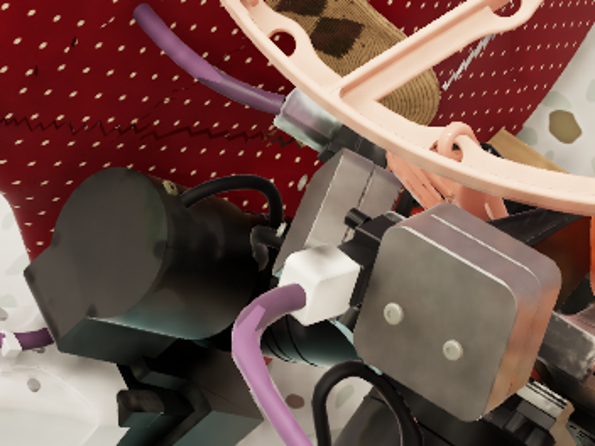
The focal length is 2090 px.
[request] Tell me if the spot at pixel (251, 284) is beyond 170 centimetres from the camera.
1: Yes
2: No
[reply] 2
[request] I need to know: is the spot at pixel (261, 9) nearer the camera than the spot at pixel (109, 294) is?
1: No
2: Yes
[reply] 2
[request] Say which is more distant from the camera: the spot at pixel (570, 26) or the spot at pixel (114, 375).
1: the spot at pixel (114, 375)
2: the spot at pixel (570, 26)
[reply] 2
